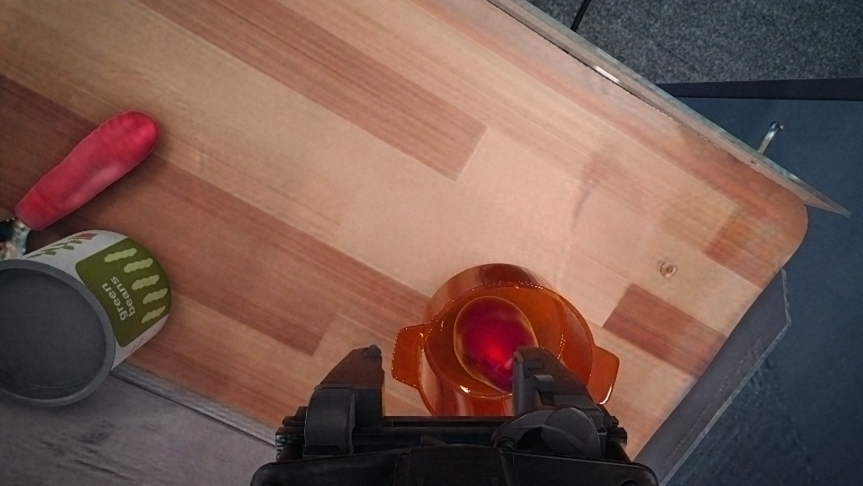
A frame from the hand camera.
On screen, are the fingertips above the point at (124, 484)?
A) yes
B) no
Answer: A
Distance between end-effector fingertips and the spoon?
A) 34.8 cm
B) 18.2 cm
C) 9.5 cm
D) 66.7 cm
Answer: B
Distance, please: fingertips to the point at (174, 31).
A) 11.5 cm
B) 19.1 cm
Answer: B
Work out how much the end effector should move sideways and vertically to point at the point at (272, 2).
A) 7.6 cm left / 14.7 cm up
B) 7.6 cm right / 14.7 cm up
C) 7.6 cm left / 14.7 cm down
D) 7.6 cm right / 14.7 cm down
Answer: A
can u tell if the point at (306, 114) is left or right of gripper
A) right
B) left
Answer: B
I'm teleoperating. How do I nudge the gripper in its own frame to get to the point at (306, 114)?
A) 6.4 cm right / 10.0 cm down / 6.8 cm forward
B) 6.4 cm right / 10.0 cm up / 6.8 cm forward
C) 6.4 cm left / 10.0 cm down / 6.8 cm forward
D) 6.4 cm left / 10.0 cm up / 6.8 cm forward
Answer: D
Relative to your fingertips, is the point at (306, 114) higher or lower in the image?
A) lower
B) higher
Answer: B
